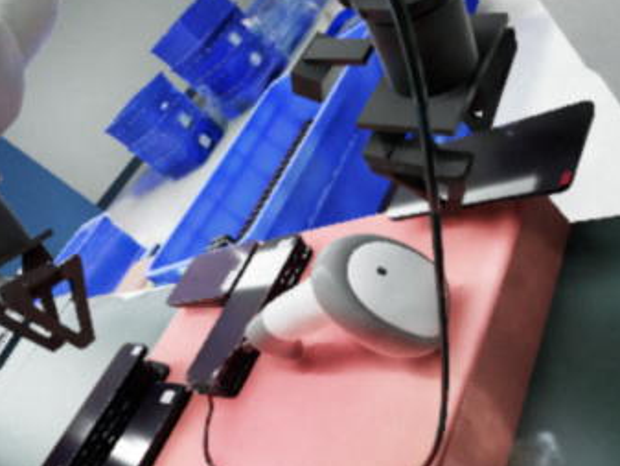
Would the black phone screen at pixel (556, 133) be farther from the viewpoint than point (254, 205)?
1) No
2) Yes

1

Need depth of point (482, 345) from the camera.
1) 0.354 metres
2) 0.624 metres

1

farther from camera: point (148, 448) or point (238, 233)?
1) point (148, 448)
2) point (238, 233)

2

